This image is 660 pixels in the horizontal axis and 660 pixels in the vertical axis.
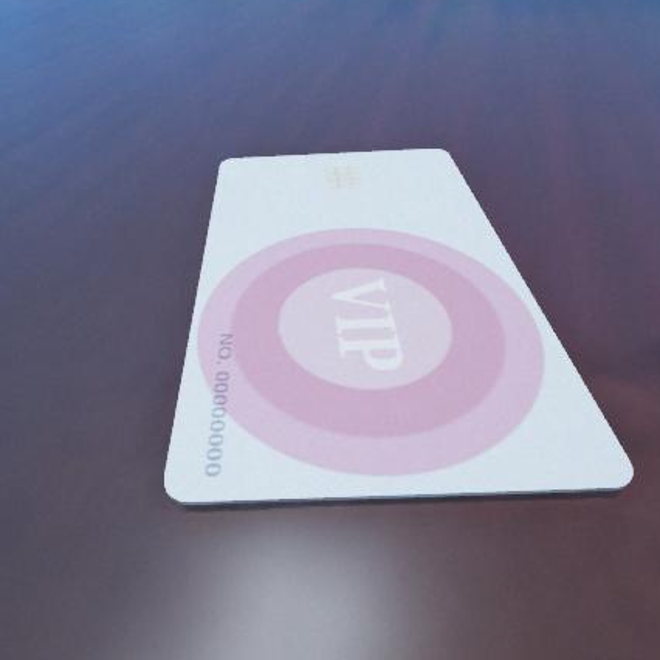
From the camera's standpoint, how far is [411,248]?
86mm

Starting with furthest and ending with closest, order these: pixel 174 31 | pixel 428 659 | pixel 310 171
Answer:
pixel 174 31 → pixel 310 171 → pixel 428 659

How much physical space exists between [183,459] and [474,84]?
0.149 metres

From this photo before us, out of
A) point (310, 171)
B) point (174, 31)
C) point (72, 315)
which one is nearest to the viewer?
point (72, 315)

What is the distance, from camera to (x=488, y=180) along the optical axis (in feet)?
0.359

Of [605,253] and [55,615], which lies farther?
[605,253]

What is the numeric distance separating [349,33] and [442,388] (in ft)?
0.617

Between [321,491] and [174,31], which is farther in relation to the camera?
[174,31]

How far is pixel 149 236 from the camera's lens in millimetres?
92

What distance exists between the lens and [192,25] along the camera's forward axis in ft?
0.695

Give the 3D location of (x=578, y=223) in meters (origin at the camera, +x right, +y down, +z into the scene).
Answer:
(0.048, -0.021, 0.097)

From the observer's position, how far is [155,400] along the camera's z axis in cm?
6.4

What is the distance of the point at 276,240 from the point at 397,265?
0.023m

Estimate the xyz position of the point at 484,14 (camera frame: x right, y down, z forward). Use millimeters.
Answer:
(68, -141, 216)

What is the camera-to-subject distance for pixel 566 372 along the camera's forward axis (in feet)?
0.220

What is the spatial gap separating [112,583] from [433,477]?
0.037 m

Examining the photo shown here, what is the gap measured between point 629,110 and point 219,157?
0.371ft

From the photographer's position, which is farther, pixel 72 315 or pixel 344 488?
pixel 72 315

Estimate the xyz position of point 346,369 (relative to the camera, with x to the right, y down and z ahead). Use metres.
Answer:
(0.002, 0.006, 0.066)

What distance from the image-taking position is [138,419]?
0.203 ft

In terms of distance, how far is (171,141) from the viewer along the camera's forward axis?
0.406ft

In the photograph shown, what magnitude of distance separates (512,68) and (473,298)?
4.92 inches

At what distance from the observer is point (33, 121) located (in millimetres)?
134
